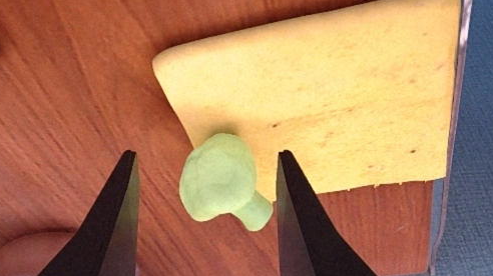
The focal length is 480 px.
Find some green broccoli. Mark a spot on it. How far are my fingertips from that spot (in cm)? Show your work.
Where the fingertips would meet: at (207, 169), depth ≈ 11.7 cm
Green broccoli: at (231, 175), depth ≈ 17.1 cm
Ahead = object depth − fingertip depth = 17.1 − 11.7 = 5.4 cm
Right of the fingertips ≈ 0.8 cm
Down from the fingertips ≈ 1.0 cm
Straight-line distance = √(ahead² + right² + down²) = √(5.4² + 0.8² + 1.0²) = 5.5 cm
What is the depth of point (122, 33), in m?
0.169
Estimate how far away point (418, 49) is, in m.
0.163
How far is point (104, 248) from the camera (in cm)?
8.6
